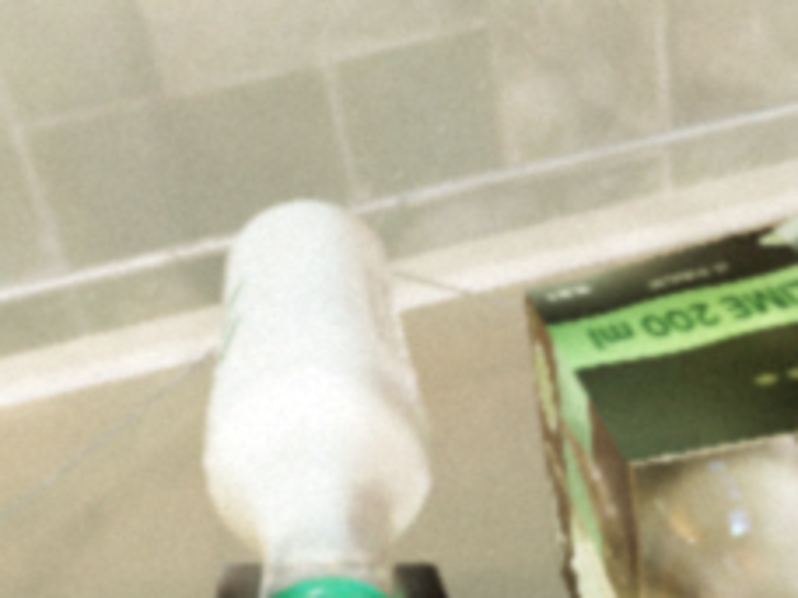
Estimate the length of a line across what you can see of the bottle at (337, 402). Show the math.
Real size ≈ 4.4 cm
Edges: (210, 402), (422, 402)
Size in pixels = 422 - 210 = 212 px
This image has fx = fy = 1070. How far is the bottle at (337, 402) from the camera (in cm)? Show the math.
Distance = focal length * real size / size in pixels = 1070 * 4.4 / 212 = 22.2 cm
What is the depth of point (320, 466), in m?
0.202
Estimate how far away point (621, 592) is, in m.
0.256
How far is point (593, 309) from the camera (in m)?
0.294
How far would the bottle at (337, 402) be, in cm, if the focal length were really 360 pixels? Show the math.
Distance = focal length * real size / size in pixels = 360 * 4.4 / 212 = 7.5 cm
